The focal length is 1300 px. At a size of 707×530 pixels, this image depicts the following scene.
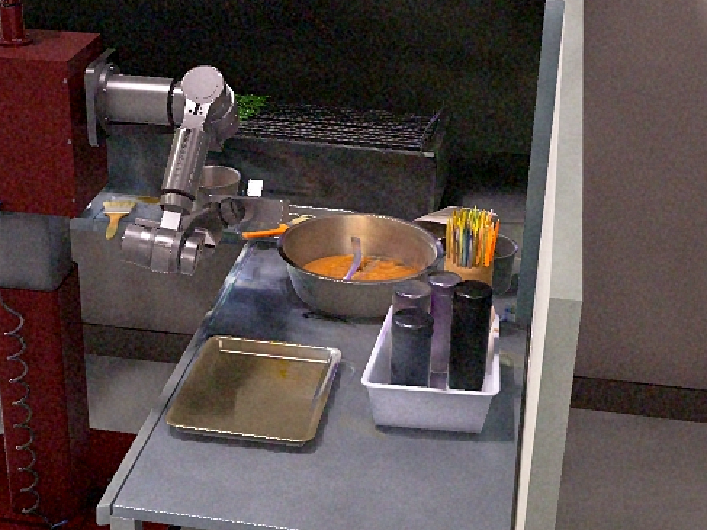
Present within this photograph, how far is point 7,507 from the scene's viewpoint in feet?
8.728

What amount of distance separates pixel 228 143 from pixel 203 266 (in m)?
0.820

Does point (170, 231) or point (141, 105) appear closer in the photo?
point (170, 231)

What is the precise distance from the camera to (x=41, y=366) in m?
2.474

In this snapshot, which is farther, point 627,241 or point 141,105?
point 627,241

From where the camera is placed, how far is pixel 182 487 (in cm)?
203.4

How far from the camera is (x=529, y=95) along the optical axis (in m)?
3.321

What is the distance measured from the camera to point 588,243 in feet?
11.517

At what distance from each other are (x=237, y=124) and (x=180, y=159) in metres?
0.209

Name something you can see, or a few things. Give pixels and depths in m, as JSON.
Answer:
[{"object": "metal tray", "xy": [288, 375], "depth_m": 2.352}, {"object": "white bin", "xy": [427, 405], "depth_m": 2.178}]

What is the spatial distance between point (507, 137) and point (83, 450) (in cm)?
139.4

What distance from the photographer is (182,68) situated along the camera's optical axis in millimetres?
3436

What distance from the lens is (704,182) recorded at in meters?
3.389

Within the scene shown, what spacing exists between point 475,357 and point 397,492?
330 mm

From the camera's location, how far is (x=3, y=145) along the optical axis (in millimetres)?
2262

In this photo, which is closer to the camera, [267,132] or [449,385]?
[449,385]

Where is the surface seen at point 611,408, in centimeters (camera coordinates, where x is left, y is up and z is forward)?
(-72.8, -40.6, 369.9)

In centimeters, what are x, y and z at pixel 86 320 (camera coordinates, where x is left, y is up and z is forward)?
(80.0, -16.5, 386.6)
